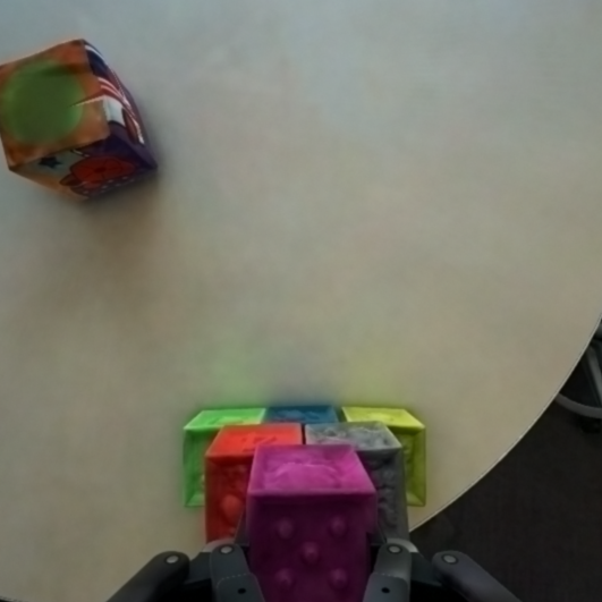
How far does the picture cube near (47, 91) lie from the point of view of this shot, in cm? 25.8
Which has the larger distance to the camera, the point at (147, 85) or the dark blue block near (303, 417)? point at (147, 85)
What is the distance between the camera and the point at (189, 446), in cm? 27.0
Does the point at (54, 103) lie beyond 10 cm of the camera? yes
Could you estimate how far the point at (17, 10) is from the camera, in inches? 13.6
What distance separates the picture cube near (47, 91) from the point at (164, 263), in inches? 5.7
